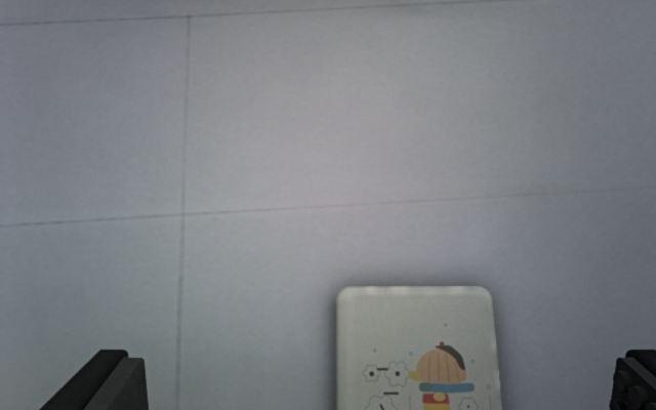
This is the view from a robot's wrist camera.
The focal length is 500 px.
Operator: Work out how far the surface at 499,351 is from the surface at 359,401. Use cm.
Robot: 5.5
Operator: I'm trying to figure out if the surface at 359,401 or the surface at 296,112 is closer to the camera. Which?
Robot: surface at 359,401
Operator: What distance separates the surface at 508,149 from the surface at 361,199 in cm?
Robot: 6.4
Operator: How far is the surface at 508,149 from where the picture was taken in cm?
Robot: 20.6
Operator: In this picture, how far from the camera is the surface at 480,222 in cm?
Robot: 19.7
